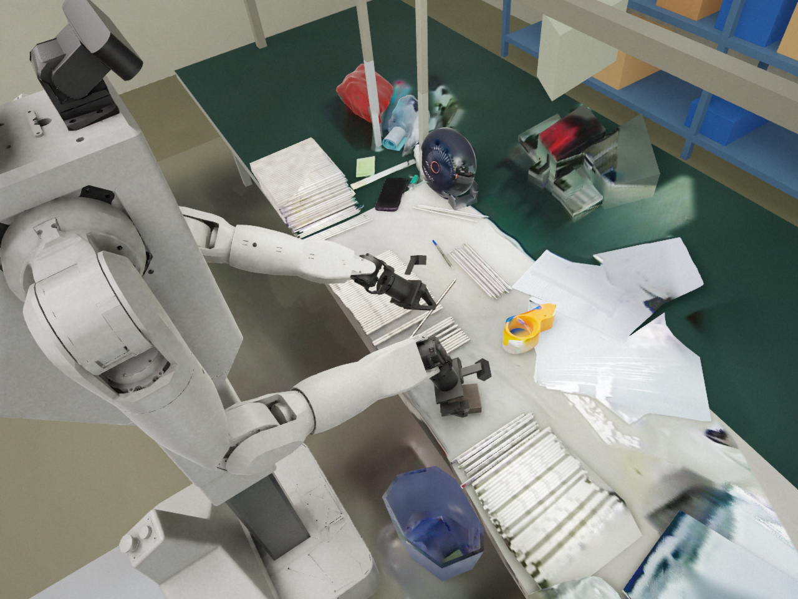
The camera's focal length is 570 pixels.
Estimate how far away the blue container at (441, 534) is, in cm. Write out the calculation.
Physical size: about 34.6 cm
Edges: (407, 472), (463, 572)
Size in pixels = sqrt((463 - 407)^2 + (572 - 472)^2) = 115 px
Depth = focal length * physical size / size in pixels = 570 * 34.6 / 115 = 171.5 cm
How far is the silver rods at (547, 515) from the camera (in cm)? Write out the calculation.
Physical size: about 25.5 cm
Edges: (507, 547), (599, 477)
Size in pixels = sqrt((599 - 507)^2 + (547 - 477)^2) = 116 px
Depth = focal length * physical size / size in pixels = 570 * 25.5 / 116 = 125.3 cm
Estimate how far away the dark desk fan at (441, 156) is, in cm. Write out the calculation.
Physical size: about 21.6 cm
Edges: (424, 139), (471, 186)
Size in pixels = sqrt((471 - 424)^2 + (186 - 139)^2) = 66 px
Depth = focal length * physical size / size in pixels = 570 * 21.6 / 66 = 186.5 cm
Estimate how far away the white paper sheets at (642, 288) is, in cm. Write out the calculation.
Physical size: about 43.2 cm
Edges: (541, 298), (703, 283)
Size in pixels = sqrt((703 - 541)^2 + (298 - 283)^2) = 163 px
Depth = focal length * physical size / size in pixels = 570 * 43.2 / 163 = 151.1 cm
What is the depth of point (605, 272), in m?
1.64
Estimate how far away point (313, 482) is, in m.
1.81
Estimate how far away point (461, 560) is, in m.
1.61
